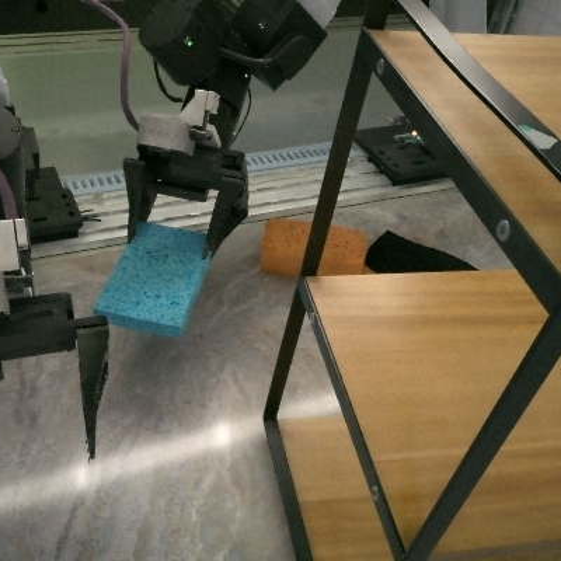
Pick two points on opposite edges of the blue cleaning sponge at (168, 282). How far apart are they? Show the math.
Physical size ≈ 7.8 cm
Edges: (117, 263), (197, 293)
Apparent size = √((197 − 117)² + (293 − 263)²) = 85 px
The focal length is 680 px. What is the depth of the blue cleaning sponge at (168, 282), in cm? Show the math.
Depth = focal length × physical size / apparent size = 680 × 7.8 / 85 = 62.4 cm
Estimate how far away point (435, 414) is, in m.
0.38
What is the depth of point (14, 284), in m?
0.38
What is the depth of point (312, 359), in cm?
64.7
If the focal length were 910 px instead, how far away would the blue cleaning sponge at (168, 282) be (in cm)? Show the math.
Depth = focal length × physical size / apparent size = 910 × 7.8 / 85 = 83.5 cm
